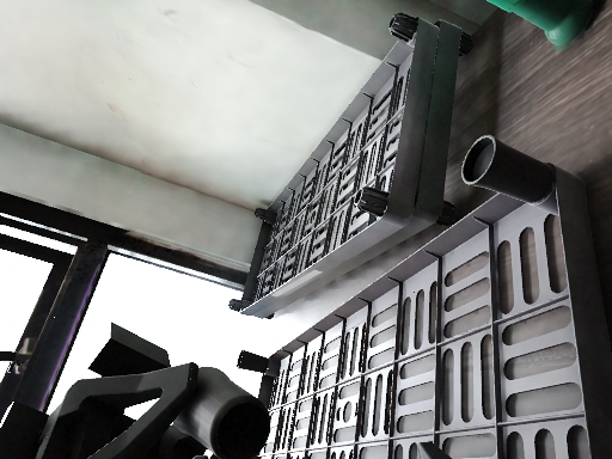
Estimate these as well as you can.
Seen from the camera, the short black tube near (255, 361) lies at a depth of 67.8 cm.
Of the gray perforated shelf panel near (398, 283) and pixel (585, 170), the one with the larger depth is the gray perforated shelf panel near (398, 283).
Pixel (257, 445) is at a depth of 17.0 cm.
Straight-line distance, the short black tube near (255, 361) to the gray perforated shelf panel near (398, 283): 33.0 cm.
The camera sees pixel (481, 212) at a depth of 31.3 cm.
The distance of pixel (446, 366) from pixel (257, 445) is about 19.3 cm.
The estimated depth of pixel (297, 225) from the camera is 71.6 cm.
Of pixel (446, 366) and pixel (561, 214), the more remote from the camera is pixel (446, 366).
